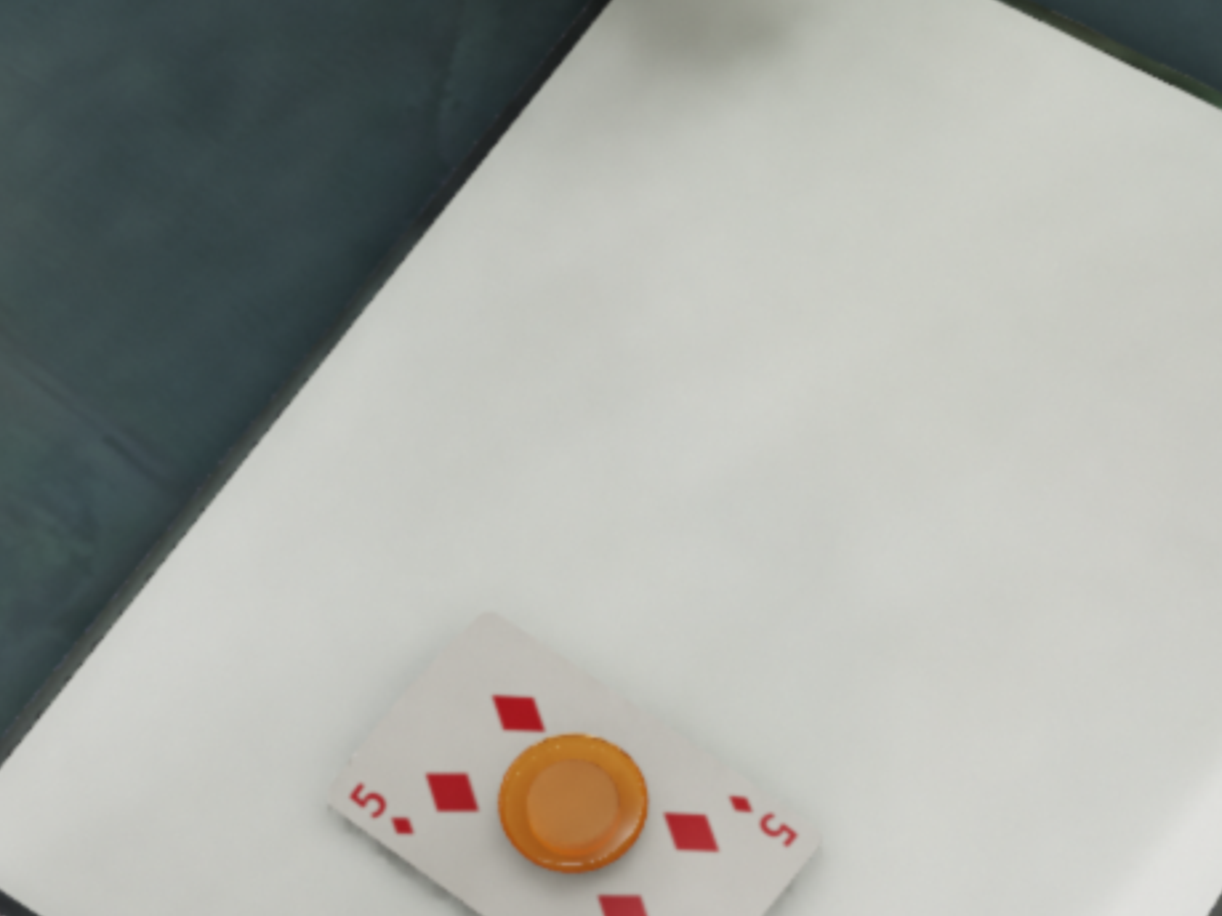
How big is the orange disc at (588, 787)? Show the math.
Real span ≈ 3.0 cm
Edges: (522, 854), (625, 751)
Span in pixels = √((625 - 522)² + (854 - 751)²) = 146 px
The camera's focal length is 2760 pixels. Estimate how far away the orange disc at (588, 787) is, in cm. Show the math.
Distance = focal length × real span / span in pixels = 2760 × 3.0 / 146 = 56.7 cm
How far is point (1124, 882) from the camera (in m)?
0.550
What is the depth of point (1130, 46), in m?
0.637
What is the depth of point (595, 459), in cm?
59.6
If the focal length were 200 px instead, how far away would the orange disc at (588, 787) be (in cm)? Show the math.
Distance = focal length × real span / span in pixels = 200 × 3.0 / 146 = 4.1 cm
